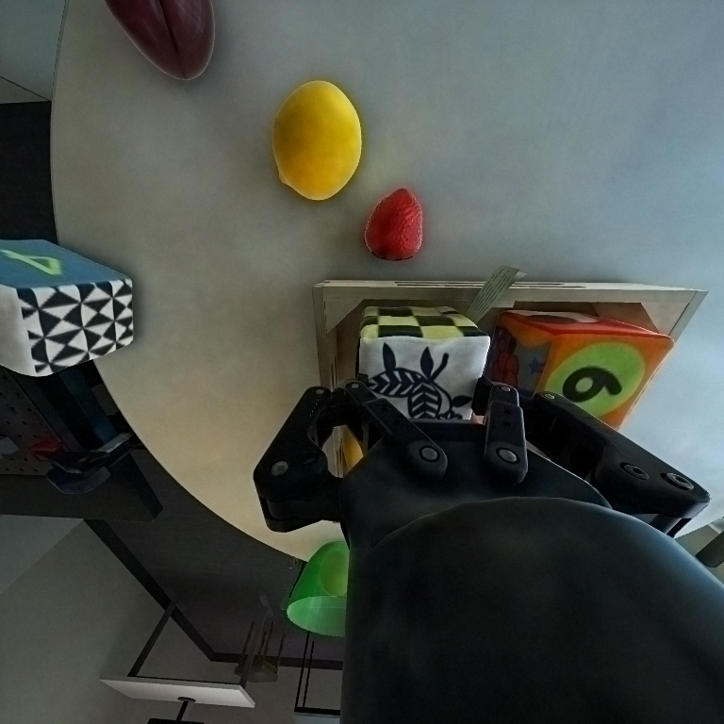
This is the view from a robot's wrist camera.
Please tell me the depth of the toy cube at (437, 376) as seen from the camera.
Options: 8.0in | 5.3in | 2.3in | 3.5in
5.3in
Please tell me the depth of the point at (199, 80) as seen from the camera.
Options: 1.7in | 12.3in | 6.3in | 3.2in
6.3in
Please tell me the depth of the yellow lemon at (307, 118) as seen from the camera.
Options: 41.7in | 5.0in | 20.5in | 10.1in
5.0in
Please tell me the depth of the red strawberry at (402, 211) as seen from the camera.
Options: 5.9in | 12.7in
5.9in
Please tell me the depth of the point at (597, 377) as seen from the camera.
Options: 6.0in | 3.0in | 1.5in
6.0in
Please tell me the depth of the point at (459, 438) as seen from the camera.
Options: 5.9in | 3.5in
3.5in
